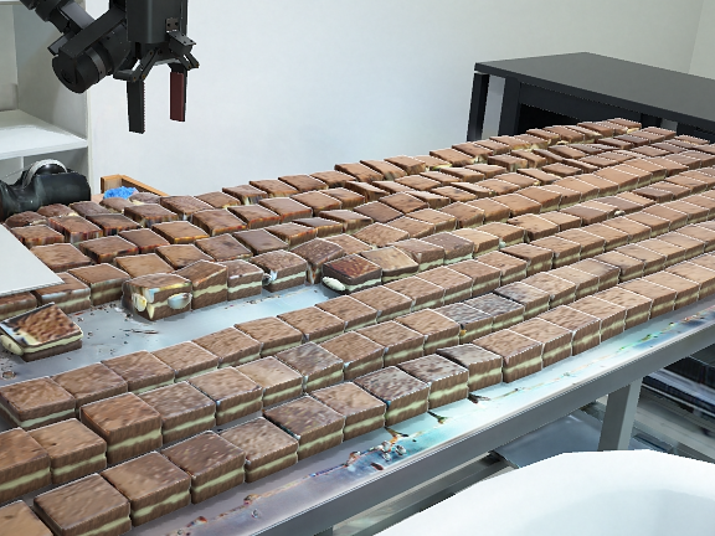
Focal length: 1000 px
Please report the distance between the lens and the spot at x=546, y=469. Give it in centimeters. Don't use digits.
forty-six centimetres
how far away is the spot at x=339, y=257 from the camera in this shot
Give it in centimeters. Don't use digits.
one hundred thirty-two centimetres
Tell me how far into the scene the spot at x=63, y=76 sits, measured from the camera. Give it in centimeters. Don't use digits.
one hundred forty-nine centimetres
